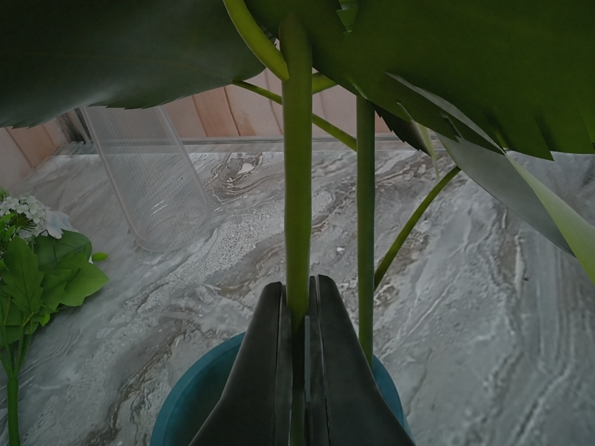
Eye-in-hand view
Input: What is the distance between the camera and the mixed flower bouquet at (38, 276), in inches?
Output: 18.5
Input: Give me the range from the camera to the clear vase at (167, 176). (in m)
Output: 0.513
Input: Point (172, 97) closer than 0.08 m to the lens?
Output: No
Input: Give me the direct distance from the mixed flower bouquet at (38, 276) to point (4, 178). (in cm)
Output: 35.7
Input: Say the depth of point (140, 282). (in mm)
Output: 533
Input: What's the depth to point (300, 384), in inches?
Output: 4.1
